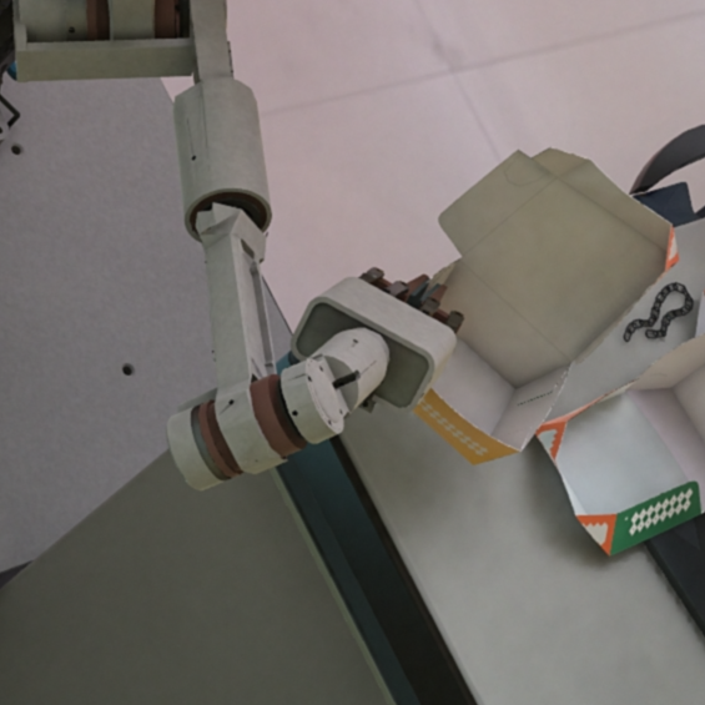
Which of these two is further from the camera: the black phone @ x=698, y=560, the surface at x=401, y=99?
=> surface at x=401, y=99
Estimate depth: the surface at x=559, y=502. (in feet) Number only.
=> 6.7
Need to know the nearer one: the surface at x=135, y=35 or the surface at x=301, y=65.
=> surface at x=135, y=35
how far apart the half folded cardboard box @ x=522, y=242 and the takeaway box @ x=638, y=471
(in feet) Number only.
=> 0.8
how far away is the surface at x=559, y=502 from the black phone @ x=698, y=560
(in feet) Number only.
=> 0.4
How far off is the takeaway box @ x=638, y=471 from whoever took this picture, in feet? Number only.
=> 6.8
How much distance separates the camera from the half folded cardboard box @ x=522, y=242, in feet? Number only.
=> 6.3
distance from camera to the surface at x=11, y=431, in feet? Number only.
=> 7.8
